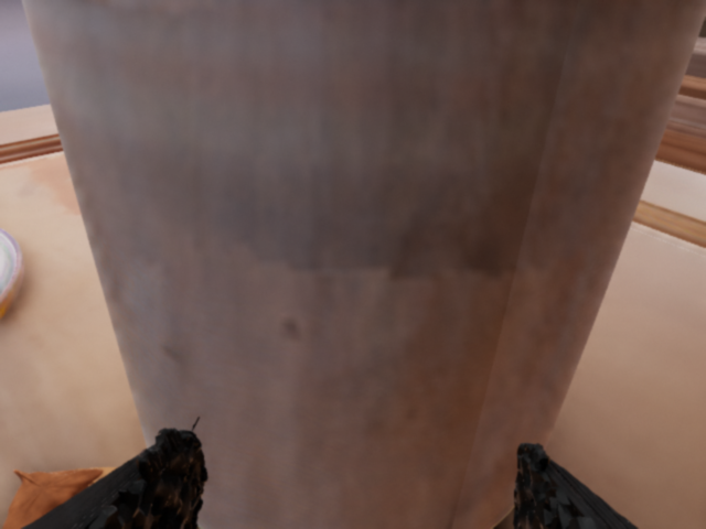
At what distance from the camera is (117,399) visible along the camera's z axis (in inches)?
8.97

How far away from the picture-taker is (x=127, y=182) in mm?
108

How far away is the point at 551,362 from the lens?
5.47 inches

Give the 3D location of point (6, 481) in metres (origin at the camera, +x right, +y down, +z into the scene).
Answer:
(-0.127, 0.080, 0.194)

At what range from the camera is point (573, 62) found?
0.088 meters

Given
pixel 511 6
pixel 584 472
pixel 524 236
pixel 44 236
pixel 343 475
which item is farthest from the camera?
pixel 44 236

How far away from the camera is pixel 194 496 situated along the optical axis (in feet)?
0.308

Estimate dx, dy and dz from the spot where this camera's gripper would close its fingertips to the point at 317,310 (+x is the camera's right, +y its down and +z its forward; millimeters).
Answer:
(-8, -27, 12)

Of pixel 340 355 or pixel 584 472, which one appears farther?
pixel 584 472

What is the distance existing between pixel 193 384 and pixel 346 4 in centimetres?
9.7

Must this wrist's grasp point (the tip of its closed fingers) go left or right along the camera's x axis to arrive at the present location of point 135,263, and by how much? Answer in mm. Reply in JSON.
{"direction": "left", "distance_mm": 51}

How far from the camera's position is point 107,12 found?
8.9cm

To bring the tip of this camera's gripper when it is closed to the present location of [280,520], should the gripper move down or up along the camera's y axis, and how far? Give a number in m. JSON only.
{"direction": "down", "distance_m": 0.038}

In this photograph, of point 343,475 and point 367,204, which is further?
point 343,475

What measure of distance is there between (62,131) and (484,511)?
163 millimetres

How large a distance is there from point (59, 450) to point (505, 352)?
0.179 metres

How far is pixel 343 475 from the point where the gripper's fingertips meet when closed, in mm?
47

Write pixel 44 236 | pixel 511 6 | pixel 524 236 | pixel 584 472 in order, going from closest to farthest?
pixel 511 6
pixel 524 236
pixel 584 472
pixel 44 236

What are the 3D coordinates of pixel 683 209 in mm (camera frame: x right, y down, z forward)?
(243, -40, 389)

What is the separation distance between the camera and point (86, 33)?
94 mm

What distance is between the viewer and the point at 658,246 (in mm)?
354

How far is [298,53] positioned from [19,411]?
21.3cm

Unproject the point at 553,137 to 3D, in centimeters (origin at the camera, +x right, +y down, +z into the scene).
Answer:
(3.6, -2.3, 9.5)

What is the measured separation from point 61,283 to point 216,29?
26.2 centimetres

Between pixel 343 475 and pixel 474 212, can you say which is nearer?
pixel 474 212

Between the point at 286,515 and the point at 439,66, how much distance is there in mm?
129

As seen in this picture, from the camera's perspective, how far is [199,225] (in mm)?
104
